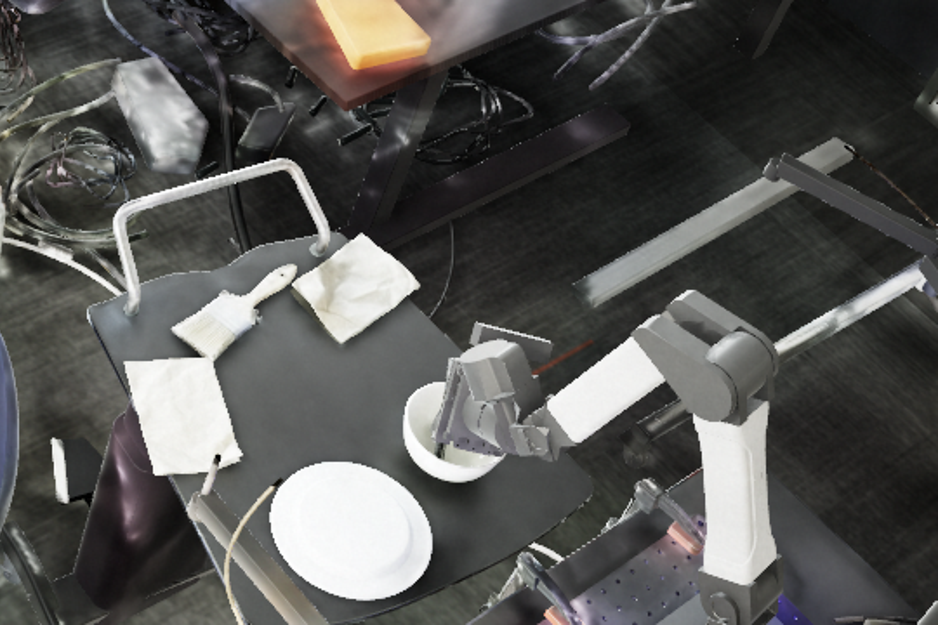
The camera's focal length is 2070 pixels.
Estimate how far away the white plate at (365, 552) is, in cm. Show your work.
Physical span: about 19.2 cm
Edges: (276, 493), (425, 567)
Span in pixels = sqrt((425 - 276)^2 + (567 - 493)^2) = 166 px
Depth = focal length * physical span / span in pixels = 2070 * 19.2 / 166 = 239.4 cm
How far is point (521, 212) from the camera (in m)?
3.899
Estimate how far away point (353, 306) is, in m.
2.621
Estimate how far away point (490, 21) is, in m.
3.319
